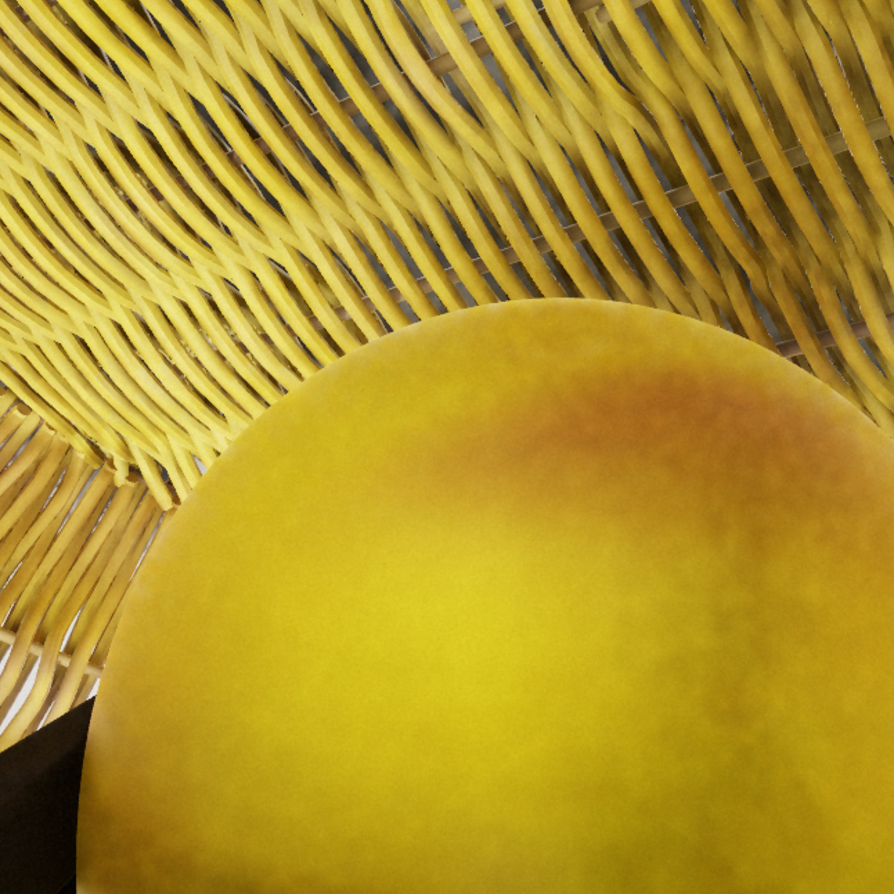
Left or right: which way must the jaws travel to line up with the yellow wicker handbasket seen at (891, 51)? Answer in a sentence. The side of the gripper that the yellow wicker handbasket seen at (891, 51) is on is the right.
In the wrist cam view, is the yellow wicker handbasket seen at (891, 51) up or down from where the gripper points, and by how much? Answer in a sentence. In the wrist camera image, the vertical offset of the yellow wicker handbasket seen at (891, 51) from the gripper's pointing line is 4.3 centimetres up.
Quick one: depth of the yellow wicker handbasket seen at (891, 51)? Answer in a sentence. The yellow wicker handbasket seen at (891, 51) appears at a camera distance of 16.0 centimetres.
